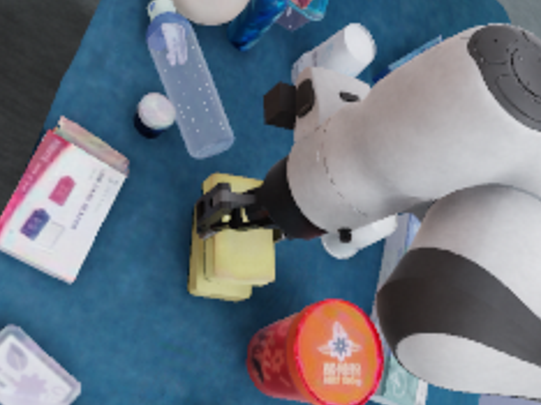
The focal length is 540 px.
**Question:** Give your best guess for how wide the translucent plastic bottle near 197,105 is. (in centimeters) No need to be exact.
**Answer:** About 5 centimeters

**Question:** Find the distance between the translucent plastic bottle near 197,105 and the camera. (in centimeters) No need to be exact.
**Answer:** About 60 centimeters

